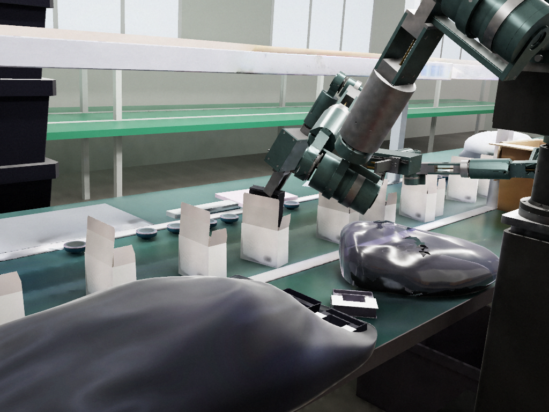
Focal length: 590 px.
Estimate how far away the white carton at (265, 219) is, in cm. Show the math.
Actual size ≈ 16.2 cm
Edges: (263, 264), (267, 196)
Size in pixels = √((267 − 263)² + (264 − 196)²) = 68 px
Depth = focal length × actual size / size in pixels = 590 × 16.2 / 68 = 140.6 cm
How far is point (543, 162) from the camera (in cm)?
102.6
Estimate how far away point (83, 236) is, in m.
1.481
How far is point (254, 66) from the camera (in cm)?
118.6
